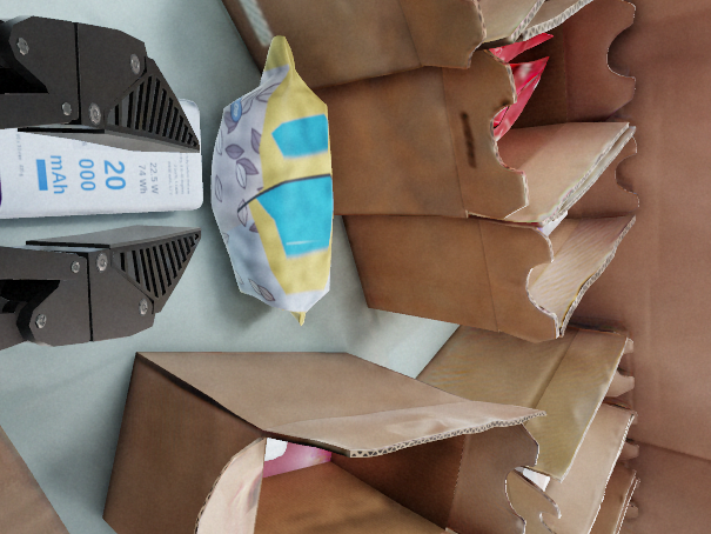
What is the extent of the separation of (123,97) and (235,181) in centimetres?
18.8

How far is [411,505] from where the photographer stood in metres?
0.422

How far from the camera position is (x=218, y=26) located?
34.8cm

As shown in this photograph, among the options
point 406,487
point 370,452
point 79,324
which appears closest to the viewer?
point 79,324

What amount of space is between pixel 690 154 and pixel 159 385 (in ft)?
1.644

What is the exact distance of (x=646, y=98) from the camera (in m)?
0.463

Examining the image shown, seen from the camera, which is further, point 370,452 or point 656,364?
point 656,364

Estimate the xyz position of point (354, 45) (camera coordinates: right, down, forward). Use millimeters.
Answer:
(-1, -138, 315)

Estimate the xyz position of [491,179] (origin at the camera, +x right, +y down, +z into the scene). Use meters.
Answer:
(0.086, -0.055, 0.318)

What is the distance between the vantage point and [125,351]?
32.8cm

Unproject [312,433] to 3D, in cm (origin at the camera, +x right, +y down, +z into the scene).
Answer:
(-2.0, 7.7, 23.3)

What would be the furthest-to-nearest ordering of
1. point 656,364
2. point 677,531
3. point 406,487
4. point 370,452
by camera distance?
point 677,531 → point 656,364 → point 406,487 → point 370,452

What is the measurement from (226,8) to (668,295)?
0.540 meters

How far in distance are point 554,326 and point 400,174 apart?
159 mm

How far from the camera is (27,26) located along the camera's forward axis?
10.5 cm

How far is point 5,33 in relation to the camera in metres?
0.100

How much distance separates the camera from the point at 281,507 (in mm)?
384

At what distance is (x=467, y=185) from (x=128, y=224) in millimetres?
222

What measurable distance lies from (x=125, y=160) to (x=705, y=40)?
1.488 feet

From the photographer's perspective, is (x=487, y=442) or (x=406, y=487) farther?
(x=406, y=487)

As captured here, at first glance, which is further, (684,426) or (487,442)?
(684,426)

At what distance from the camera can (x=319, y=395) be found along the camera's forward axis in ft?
1.056

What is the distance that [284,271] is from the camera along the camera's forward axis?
0.339 metres
